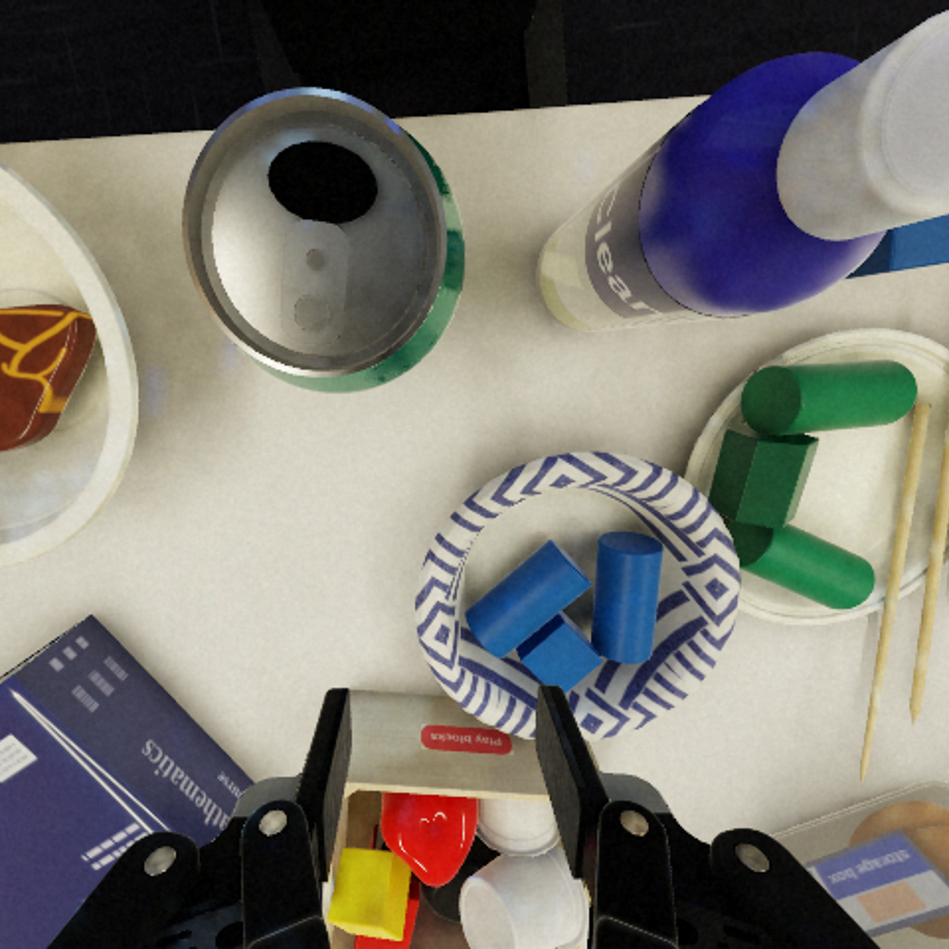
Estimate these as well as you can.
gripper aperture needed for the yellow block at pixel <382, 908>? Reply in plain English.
About 4 cm.
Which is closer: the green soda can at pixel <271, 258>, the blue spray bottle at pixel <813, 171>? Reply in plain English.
Looks like the blue spray bottle.
